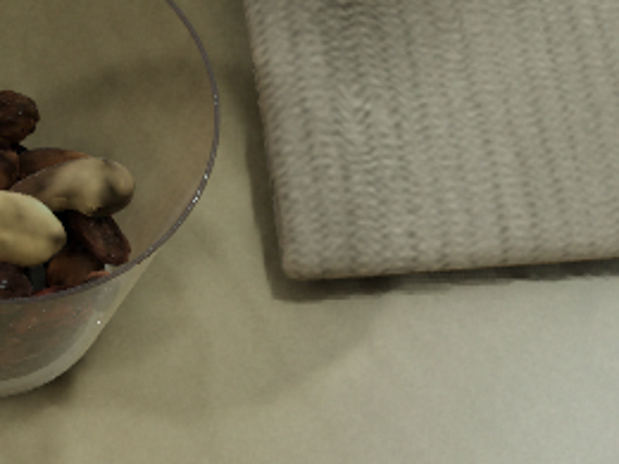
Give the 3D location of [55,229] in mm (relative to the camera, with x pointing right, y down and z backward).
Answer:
(-51, 0, -549)

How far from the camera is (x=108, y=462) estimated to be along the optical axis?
56.0 centimetres

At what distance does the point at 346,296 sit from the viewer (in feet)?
1.931

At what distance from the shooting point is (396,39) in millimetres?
614

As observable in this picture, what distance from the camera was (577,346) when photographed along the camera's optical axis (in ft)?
1.934

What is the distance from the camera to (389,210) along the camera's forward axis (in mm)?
589

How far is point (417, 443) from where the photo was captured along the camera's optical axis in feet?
1.876

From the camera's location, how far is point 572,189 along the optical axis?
60.0 centimetres

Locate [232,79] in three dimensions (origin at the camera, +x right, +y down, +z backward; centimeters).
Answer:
(-1.7, -3.4, -61.5)

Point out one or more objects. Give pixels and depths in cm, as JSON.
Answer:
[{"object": "cashew", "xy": [84, 191], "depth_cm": 55.4}]

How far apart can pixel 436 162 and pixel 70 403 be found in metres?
0.098

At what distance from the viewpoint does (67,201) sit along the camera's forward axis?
1.823 ft
